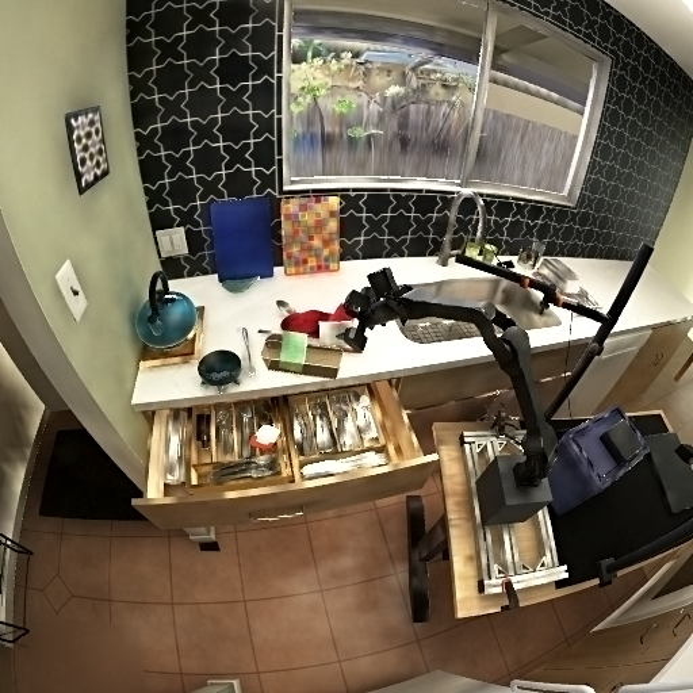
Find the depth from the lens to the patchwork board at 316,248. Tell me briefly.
Approximately 132.0 centimeters.
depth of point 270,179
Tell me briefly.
Roughly 113.7 centimeters from the viewpoint.
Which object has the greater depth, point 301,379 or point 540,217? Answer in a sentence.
I'd go with point 540,217.
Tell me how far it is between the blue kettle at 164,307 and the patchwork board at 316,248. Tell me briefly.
About 64.6 centimeters apart.
